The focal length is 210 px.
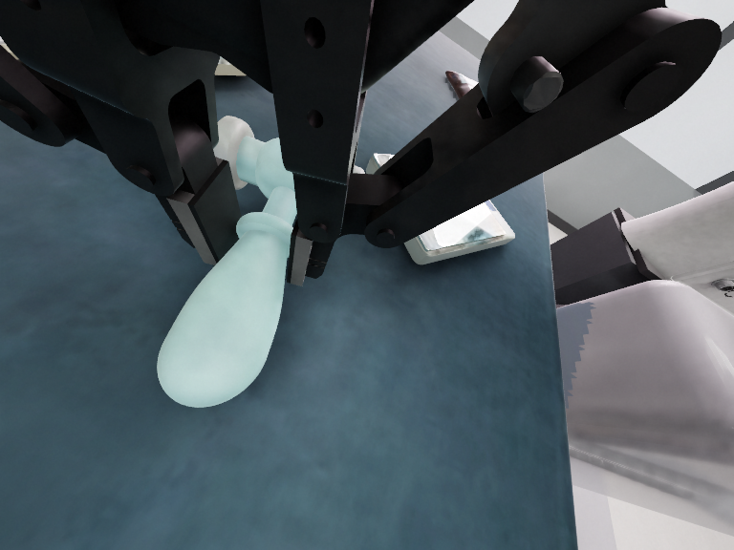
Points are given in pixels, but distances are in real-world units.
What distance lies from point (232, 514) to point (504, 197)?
34.5cm

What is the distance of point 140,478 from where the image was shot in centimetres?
7.3

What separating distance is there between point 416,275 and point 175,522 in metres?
0.156

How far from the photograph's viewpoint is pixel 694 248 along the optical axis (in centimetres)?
29.2

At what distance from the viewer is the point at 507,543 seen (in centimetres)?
10.0

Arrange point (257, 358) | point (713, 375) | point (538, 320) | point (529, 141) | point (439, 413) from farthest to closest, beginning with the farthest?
point (713, 375), point (538, 320), point (439, 413), point (257, 358), point (529, 141)

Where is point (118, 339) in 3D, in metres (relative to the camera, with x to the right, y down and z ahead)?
(-0.101, 0.026, 0.087)

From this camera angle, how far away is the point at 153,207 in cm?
11.5

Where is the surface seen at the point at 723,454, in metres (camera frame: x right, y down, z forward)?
(0.313, 0.157, 0.187)

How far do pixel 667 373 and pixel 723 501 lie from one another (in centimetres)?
14.9

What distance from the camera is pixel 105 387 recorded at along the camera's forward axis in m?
0.080

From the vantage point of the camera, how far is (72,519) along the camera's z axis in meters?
0.065

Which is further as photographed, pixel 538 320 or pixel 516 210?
pixel 516 210

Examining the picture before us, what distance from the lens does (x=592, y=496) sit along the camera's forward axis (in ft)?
1.658

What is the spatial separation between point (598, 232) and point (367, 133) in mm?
470

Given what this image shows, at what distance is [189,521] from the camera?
0.237 feet

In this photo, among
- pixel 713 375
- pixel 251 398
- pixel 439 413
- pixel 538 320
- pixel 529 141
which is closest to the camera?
pixel 529 141

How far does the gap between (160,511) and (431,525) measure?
0.105 m

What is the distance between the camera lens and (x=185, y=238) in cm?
7.9

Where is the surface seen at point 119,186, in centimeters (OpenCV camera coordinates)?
(-13.3, -4.7, 11.4)

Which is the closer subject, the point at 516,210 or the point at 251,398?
the point at 251,398

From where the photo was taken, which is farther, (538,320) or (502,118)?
(538,320)

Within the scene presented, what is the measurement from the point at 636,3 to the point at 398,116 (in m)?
0.290
